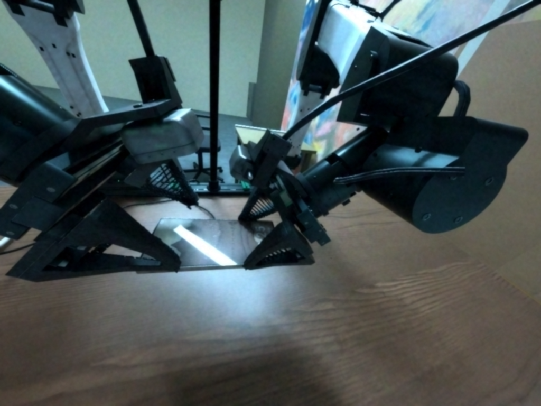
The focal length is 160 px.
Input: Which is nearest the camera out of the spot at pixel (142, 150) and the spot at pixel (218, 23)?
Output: The spot at pixel (142, 150).
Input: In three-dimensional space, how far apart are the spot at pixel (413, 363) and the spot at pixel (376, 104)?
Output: 41.1 cm.
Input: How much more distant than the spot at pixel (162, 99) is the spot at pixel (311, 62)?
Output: 19.3 cm.
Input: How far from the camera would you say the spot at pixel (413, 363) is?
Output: 27.5 cm.
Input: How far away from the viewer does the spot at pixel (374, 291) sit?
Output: 37.4 cm.
